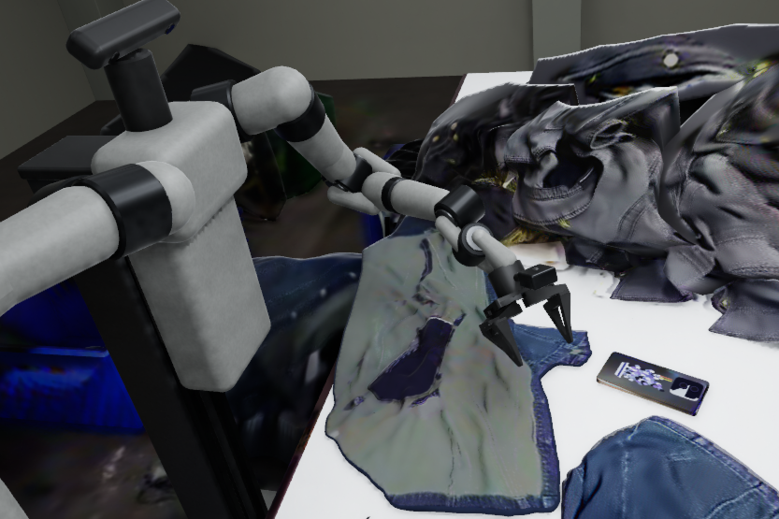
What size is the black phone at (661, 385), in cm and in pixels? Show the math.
True size ≈ 16.1 cm
Opposite edges: (603, 366), (703, 399)
Size in pixels = √((703 - 603)² + (399 - 366)²) = 105 px
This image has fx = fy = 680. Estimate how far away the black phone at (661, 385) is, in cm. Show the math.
Distance from the camera = focal length × true size / size in pixels = 680 × 16.1 / 105 = 104.3 cm
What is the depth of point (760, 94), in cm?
139.4
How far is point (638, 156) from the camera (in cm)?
127.7
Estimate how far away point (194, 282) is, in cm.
92.6
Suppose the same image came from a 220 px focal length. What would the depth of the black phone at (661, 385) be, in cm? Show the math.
Distance from the camera = focal length × true size / size in pixels = 220 × 16.1 / 105 = 33.7 cm
